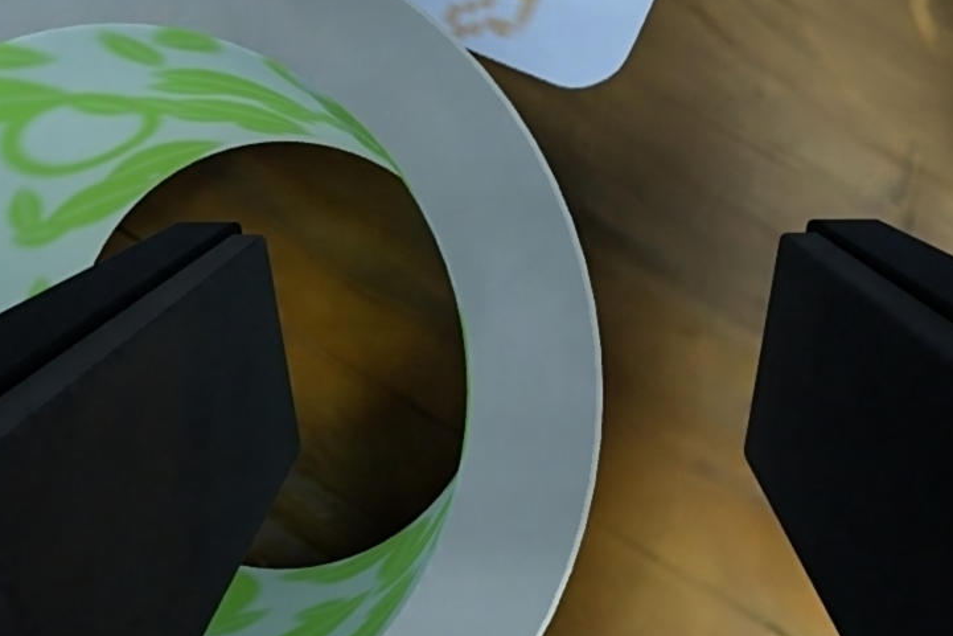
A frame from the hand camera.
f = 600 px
The left/right displacement of point x=123, y=109 relative to the tool tip is 5.7 cm left.
The lateral offset of point x=134, y=17 from the gripper fingertips is 4.2 cm left.
On the wrist cam picture, point x=134, y=17 is away from where the fingers aim, vertically, by 3.3 cm up.
To bring the jaws onto point x=123, y=109 vertically in the wrist view, the gripper should travel 2.2 cm up.
Along the tool axis, point x=134, y=17 sits beyond the tool tip by 1.2 cm.
